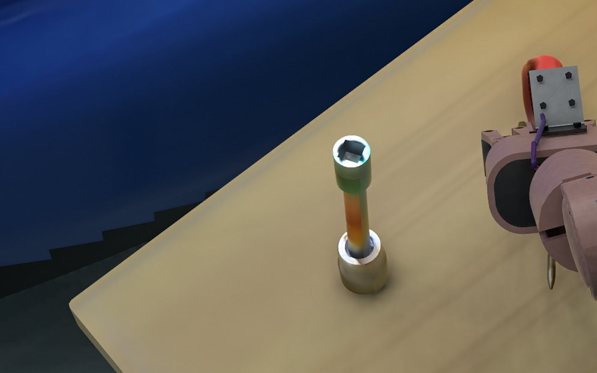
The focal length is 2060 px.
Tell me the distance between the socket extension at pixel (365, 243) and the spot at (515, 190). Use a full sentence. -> The direct distance between the socket extension at pixel (365, 243) and the spot at (515, 190) works out to 178 millimetres.
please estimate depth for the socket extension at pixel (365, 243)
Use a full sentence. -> Looking through the camera, the socket extension at pixel (365, 243) is about 1245 millimetres away.
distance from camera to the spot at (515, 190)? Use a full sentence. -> From the lens, the spot at (515, 190) is about 1087 millimetres away.
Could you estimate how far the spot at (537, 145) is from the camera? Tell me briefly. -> The depth of the spot at (537, 145) is 1104 millimetres.
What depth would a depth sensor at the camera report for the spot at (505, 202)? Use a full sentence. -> From the viewpoint of this photo, the spot at (505, 202) is 1088 millimetres away.
